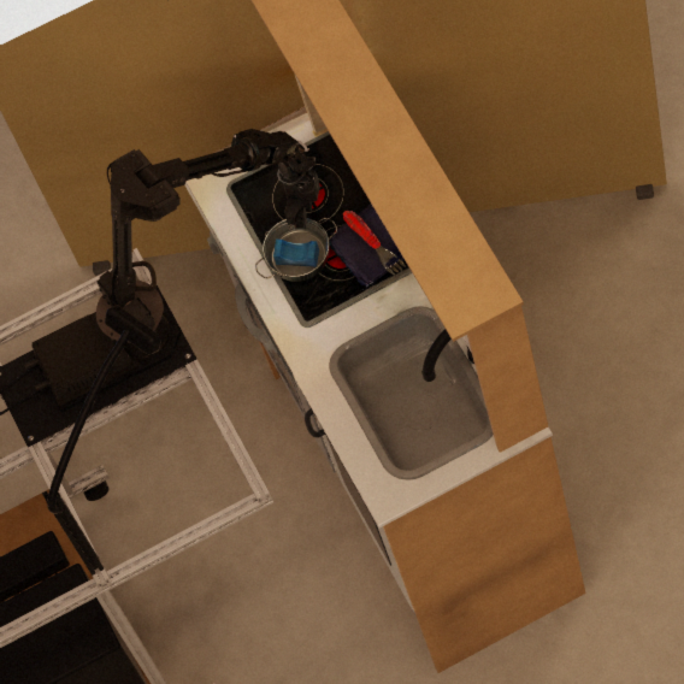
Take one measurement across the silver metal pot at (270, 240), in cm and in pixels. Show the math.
Physical size ≈ 9.9 cm
Opposite edges: (262, 249), (328, 249)
Size in the image = 328 - 262 = 66 px
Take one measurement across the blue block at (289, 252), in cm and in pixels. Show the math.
Physical size ≈ 6.7 cm
Opposite edges: (273, 252), (319, 254)
Size in the image = √((319 - 273)² + (254 - 252)²) = 46 px
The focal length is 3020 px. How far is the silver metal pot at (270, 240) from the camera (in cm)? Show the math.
Depth = focal length × physical size / size in the image = 3020 × 9.9 / 66 = 453.0 cm
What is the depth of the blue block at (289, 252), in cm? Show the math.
Depth = focal length × physical size / size in the image = 3020 × 6.7 / 46 = 439.9 cm
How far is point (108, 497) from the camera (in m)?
5.105
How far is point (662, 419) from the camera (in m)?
5.055
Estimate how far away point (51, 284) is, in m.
5.306
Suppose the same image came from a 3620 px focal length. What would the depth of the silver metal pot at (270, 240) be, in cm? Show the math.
Depth = focal length × physical size / size in the image = 3620 × 9.9 / 66 = 543.0 cm
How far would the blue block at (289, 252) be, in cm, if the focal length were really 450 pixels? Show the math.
Depth = focal length × physical size / size in the image = 450 × 6.7 / 46 = 65.5 cm
